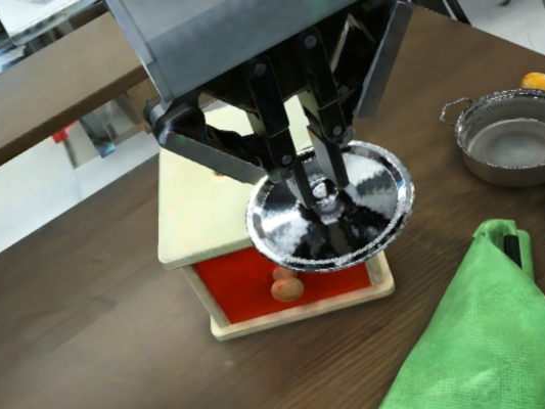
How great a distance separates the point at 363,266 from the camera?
0.436m

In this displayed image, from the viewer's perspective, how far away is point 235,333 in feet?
1.529

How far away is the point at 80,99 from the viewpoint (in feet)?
1.759

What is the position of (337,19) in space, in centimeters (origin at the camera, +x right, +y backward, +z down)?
(2.9, -26.7, -8.3)

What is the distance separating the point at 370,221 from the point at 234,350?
19.2cm

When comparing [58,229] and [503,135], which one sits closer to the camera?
[503,135]

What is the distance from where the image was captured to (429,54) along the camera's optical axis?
2.131 feet

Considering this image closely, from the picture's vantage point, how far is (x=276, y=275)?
425 mm

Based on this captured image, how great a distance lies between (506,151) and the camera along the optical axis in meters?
0.523

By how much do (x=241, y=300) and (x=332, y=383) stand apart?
9.0 cm

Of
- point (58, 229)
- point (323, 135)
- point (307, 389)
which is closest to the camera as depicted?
point (323, 135)

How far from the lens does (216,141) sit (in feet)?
0.917

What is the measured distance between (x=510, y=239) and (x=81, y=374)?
0.353 metres

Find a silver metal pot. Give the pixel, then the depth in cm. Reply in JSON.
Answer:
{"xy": [526, 122], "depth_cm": 54.1}

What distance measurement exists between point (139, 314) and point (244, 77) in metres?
0.313

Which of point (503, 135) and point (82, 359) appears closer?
point (82, 359)

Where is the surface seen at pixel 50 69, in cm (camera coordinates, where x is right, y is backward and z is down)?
(-22.4, -59.8, -13.7)

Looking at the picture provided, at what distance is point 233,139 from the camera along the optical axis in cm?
30.2
